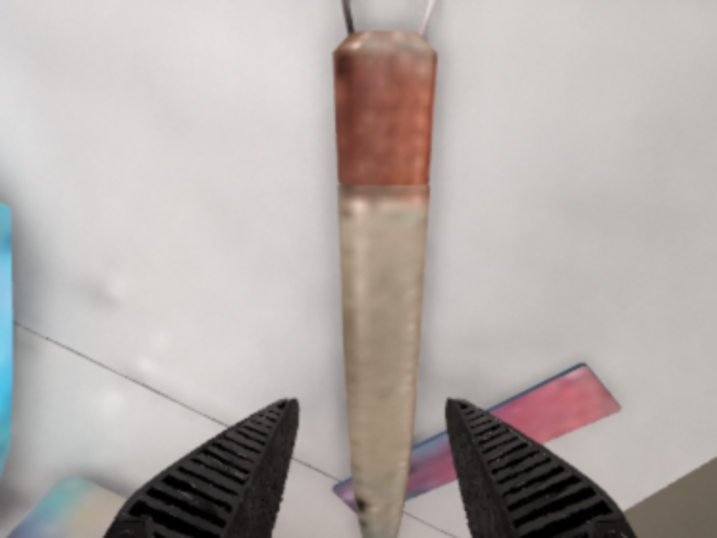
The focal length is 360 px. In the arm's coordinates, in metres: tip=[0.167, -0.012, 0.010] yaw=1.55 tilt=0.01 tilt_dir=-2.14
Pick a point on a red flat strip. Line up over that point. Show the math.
Red flat strip: at (559, 409)
Spot straight below the gripper: (373, 379)
Error right in the image ≈ 0.079 m
Error up in the image ≈ -0.021 m
Image right, in the arm's axes = (cos(yaw), sin(yaw)) = (cos(1.55), sin(1.55)) = (0.021, 1.000)
Image up, in the arm's axes = (-sin(yaw), cos(yaw)) = (-1.000, 0.021)
Move = error right × image right + error up × image up = 0.079 × (0.021, 1.000) + (-0.021) × (-1.000, 0.021) = (0.023, 0.079) m
Goal = tip + move = (0.167, -0.012) + (0.023, 0.079) = (0.190, 0.067) m
Distance to move = √(0.023² + 0.079²) = 0.082 m
Already lined up (within 0.02 m)? 0.082 ≥ 0.02, so no
